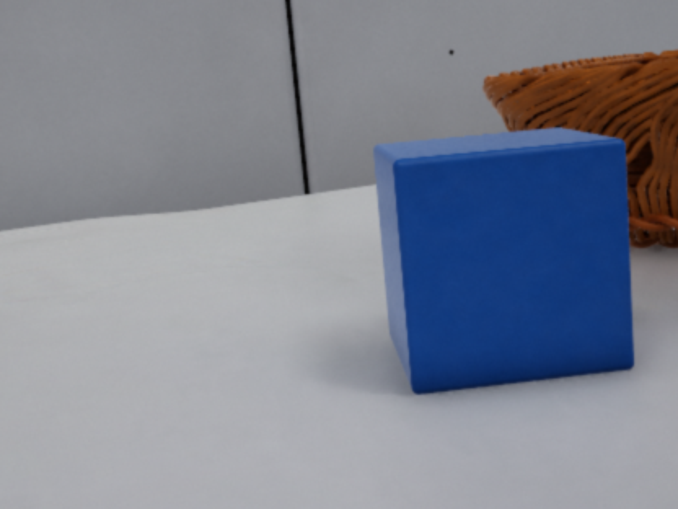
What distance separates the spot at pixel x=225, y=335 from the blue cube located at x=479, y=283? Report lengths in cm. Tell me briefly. About 9 centimetres apart.
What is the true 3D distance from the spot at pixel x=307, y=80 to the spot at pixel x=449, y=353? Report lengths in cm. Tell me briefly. 43 centimetres or so.
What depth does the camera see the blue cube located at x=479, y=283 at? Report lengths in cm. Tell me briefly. 20 centimetres from the camera.
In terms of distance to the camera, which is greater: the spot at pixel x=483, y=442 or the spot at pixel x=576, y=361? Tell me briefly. That's the spot at pixel x=576, y=361.
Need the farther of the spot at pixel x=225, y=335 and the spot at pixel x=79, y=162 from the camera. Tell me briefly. The farther one is the spot at pixel x=79, y=162.
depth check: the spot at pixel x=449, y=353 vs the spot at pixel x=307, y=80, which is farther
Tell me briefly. I'd go with the spot at pixel x=307, y=80.
